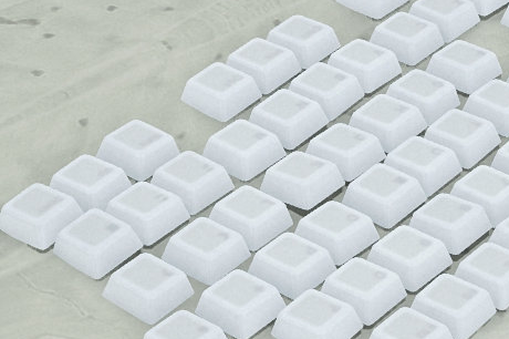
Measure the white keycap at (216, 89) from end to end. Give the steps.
Actual span ≈ 1.7 cm
Endpoints: (192, 77), (248, 105)
Span in pixels = √((248 − 192)² + (105 − 77)²) = 63 px
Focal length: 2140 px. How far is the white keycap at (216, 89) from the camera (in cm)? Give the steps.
Depth = focal length × actual span ÷ span in pixels = 2140 × 1.7 ÷ 63 = 57.7 cm
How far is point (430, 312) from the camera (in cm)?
50.0
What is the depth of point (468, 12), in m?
0.602
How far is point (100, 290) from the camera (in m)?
0.503
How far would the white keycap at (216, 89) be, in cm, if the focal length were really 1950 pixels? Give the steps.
Depth = focal length × actual span ÷ span in pixels = 1950 × 1.7 ÷ 63 = 52.6 cm
